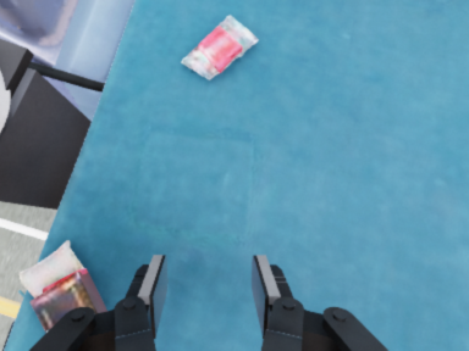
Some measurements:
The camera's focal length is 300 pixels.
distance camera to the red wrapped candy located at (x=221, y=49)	30 centimetres
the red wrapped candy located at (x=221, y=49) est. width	4 centimetres
